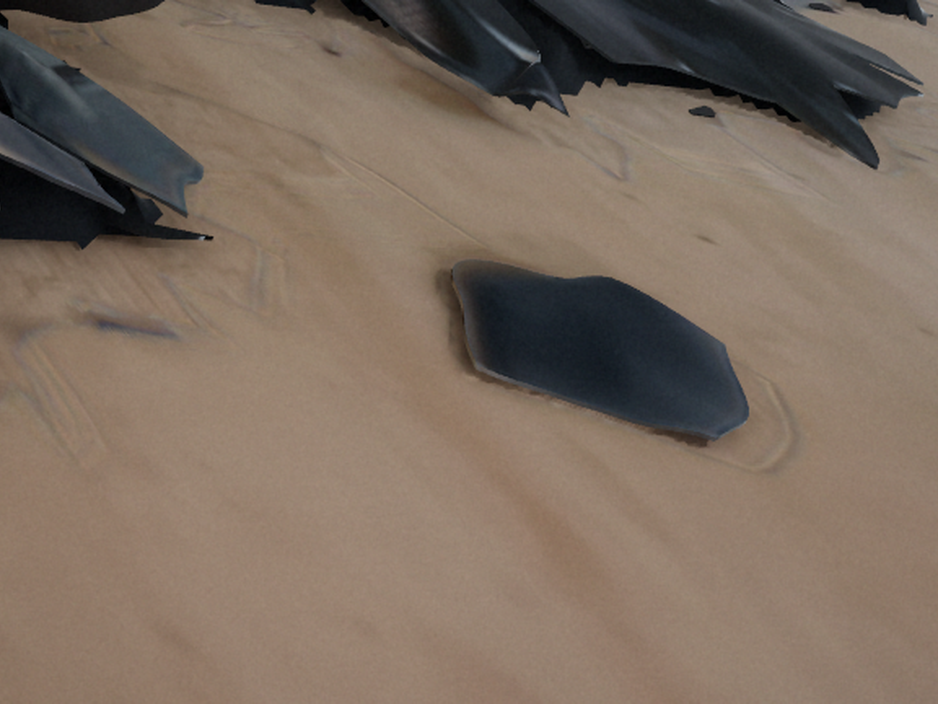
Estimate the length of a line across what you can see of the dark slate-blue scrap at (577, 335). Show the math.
True size ≈ 8.3 cm
Endpoints: (457, 295), (743, 391)
Apparent size = √((743 − 457)² + (391 − 295)²) = 302 px
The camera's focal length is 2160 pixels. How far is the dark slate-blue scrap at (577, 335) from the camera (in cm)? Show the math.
Distance = focal length × true size ÷ apparent size = 2160 × 8.3 ÷ 302 = 59.4 cm
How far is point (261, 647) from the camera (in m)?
0.423
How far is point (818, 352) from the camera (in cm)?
64.4
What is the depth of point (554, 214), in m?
0.664
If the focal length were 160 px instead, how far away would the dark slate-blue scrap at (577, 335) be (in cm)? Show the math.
Distance = focal length × true size ÷ apparent size = 160 × 8.3 ÷ 302 = 4.4 cm
